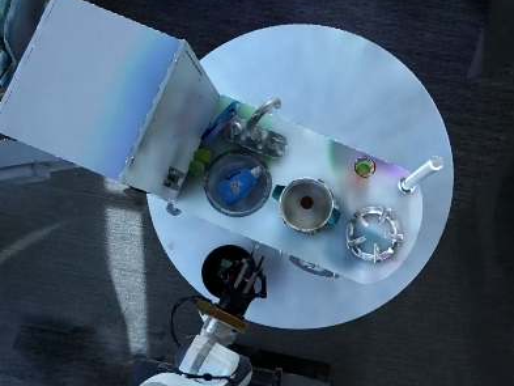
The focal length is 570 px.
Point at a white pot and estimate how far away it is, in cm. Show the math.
Position in the image: (287, 194)
Edges: (279, 212), (332, 197)
Span in pixels = sqrt((332 - 279)^2 + (212 - 197)^2) = 55 px
True span ≈ 13.3 cm
Depth = focal length * true span / span in pixels = 570 * 13.3 / 55 = 137.8 cm
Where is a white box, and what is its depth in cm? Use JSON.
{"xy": [84, 89], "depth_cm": 101.1}
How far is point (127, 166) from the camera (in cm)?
100.1
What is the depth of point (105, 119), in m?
1.007
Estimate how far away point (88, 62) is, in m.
1.016
